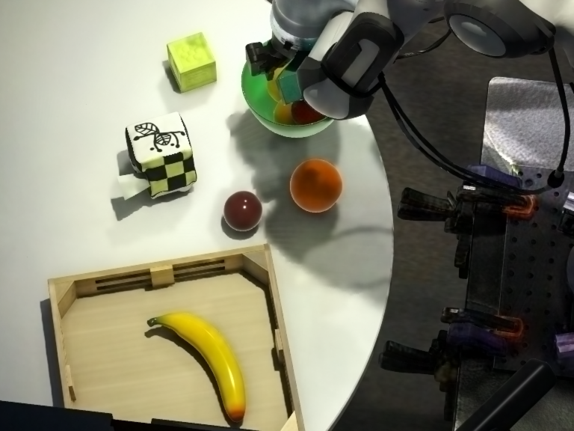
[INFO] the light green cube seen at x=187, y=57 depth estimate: 2.9 m
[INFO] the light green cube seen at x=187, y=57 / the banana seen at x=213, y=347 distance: 0.4 m
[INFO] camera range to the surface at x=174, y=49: 2.9 m
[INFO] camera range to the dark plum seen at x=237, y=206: 2.8 m
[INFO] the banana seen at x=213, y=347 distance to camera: 2.7 m
